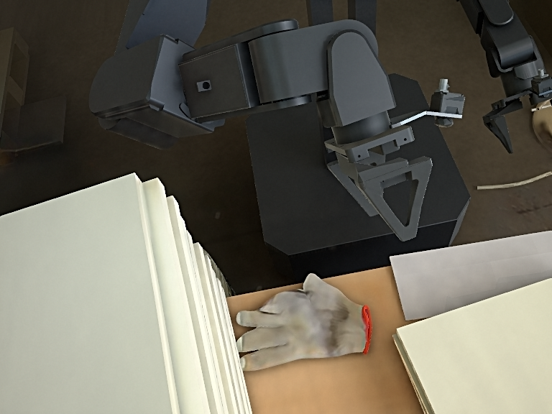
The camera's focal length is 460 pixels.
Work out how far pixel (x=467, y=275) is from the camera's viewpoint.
63.7 centimetres.
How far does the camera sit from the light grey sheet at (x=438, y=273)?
64.5 centimetres.
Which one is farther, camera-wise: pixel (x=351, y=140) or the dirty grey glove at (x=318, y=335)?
The dirty grey glove at (x=318, y=335).
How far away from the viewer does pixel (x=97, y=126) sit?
205.6 centimetres.
